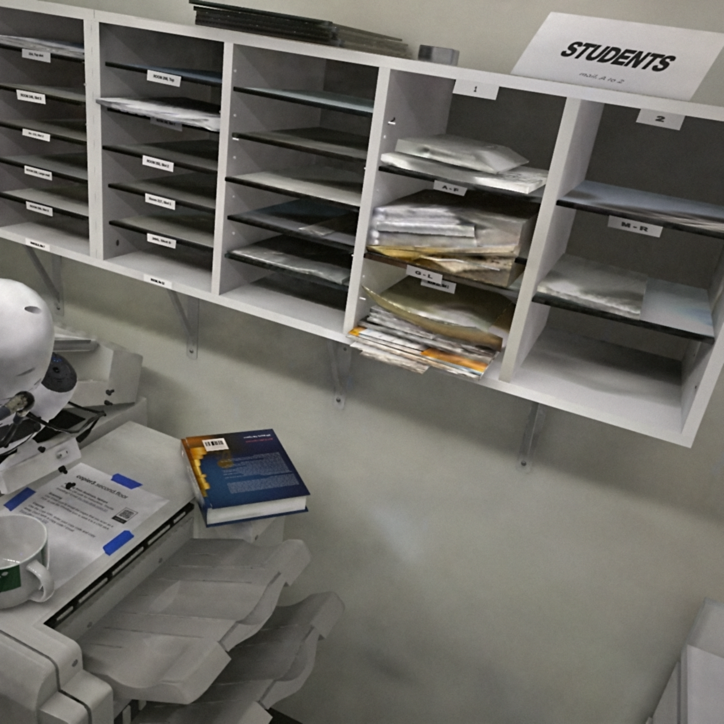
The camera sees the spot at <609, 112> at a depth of 107.9 cm.
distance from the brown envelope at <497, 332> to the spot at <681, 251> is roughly 34.0 cm
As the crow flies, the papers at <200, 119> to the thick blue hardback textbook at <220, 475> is 63.4 cm.
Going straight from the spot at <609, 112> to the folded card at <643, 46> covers 28.0 cm.
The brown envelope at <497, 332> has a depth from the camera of 105.4 cm.
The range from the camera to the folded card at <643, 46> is 80.7 cm.
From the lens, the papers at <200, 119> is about 104.1 cm away.
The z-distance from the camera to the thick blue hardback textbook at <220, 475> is 128.1 cm.
